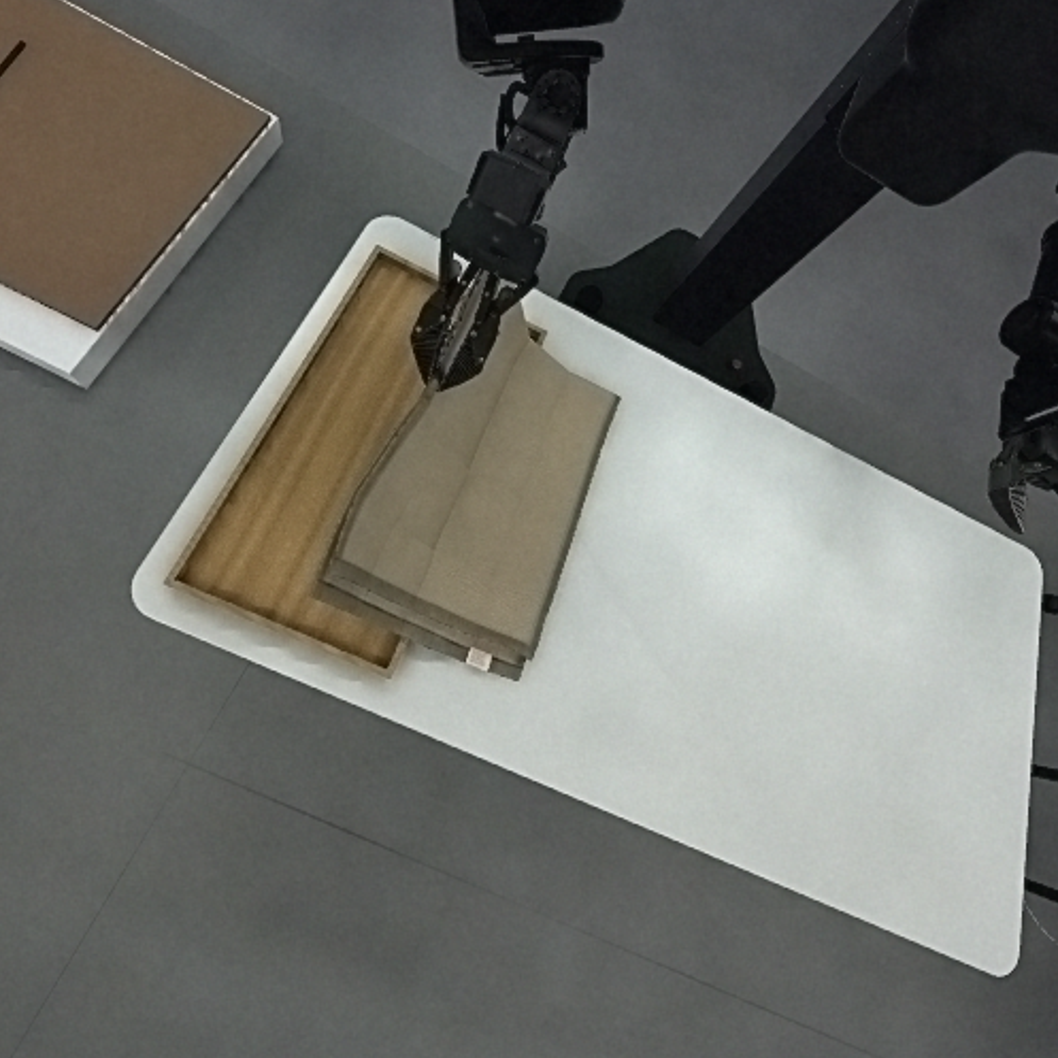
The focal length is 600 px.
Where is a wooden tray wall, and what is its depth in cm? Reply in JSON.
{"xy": [224, 499], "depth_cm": 67.1}
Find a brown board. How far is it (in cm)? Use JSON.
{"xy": [56, 224], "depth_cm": 138.7}
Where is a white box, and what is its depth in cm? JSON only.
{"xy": [45, 335], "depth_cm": 133.3}
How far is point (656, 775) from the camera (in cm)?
72.9
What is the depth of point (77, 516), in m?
1.33
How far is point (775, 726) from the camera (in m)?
0.79
